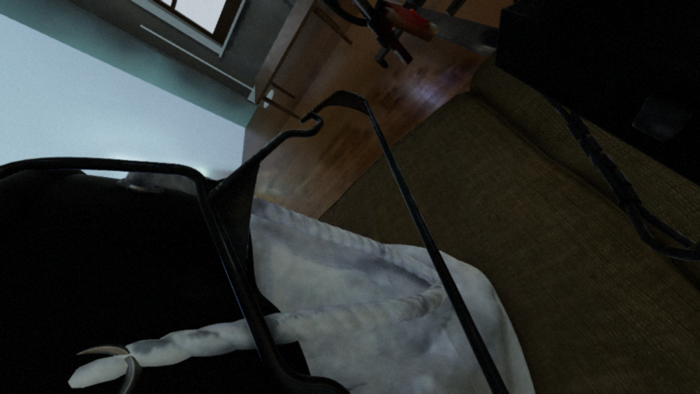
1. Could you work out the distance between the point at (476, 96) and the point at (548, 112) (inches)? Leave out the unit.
5.4
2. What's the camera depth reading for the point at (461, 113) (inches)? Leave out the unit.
18.7
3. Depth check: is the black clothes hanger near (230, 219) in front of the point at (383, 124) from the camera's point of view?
yes
